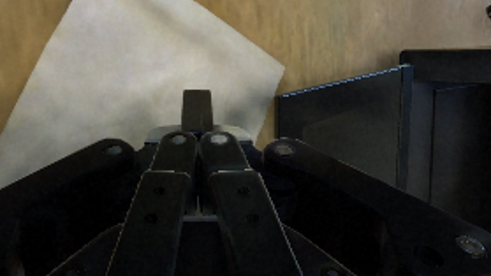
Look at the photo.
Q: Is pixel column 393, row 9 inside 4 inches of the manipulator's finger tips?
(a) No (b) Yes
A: a
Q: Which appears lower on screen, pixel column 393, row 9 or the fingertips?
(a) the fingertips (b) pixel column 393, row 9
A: a
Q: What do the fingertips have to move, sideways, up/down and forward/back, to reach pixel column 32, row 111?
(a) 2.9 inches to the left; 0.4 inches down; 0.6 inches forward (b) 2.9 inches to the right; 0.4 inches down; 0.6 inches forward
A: a
